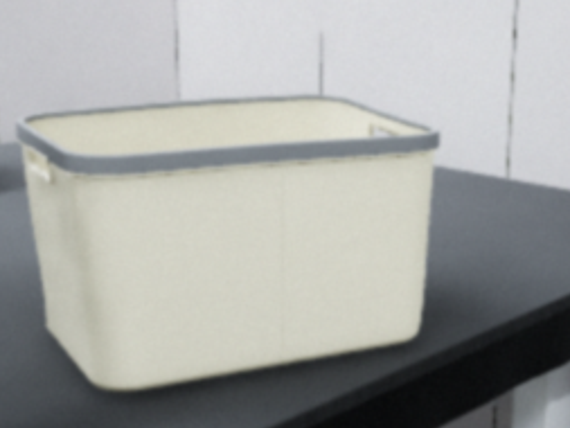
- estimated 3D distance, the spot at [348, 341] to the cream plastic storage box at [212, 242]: 171mm
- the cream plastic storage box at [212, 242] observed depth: 981mm
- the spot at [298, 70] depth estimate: 2152mm
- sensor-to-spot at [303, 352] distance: 1049mm
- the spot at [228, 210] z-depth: 980mm
